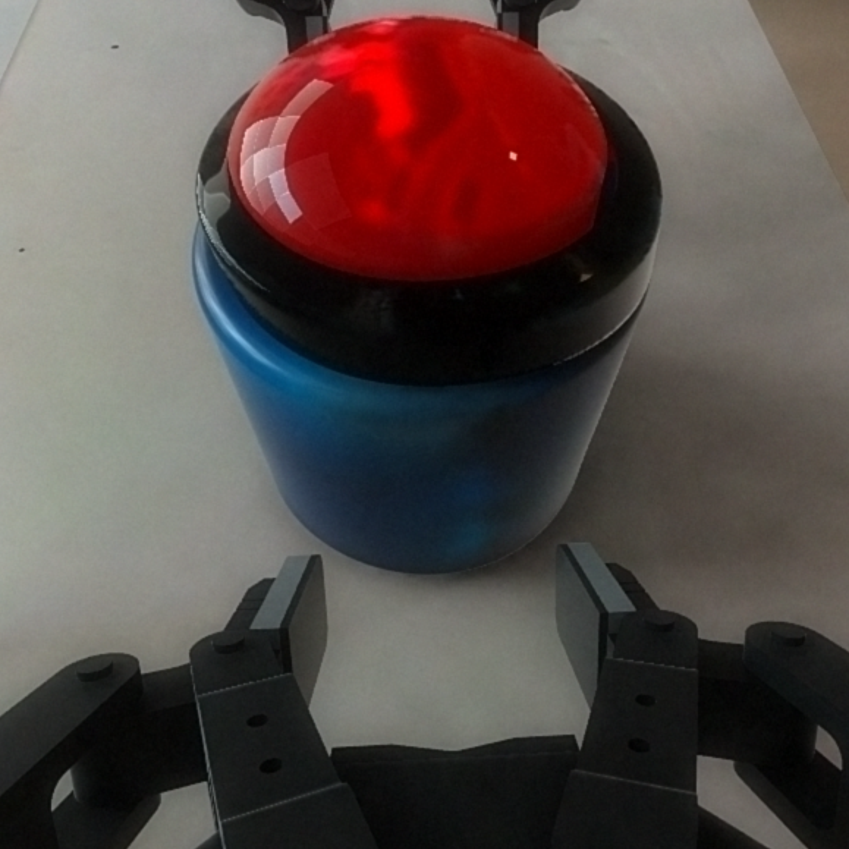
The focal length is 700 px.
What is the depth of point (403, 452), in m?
0.152
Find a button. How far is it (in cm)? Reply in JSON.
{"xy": [449, 200], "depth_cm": 12.5}
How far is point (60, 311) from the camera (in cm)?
26.4
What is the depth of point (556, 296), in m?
0.131
